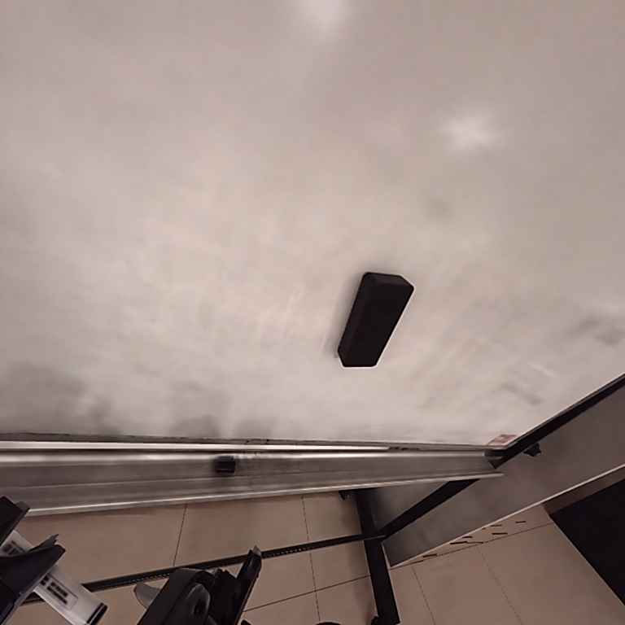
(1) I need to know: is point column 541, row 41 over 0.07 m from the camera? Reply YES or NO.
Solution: YES.
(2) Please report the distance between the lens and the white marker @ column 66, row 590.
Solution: 0.181 m.
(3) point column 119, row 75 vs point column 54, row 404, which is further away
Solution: Point column 54, row 404.
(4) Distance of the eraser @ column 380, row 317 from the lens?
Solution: 0.243 m.
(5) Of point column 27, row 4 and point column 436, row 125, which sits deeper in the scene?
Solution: Point column 436, row 125.
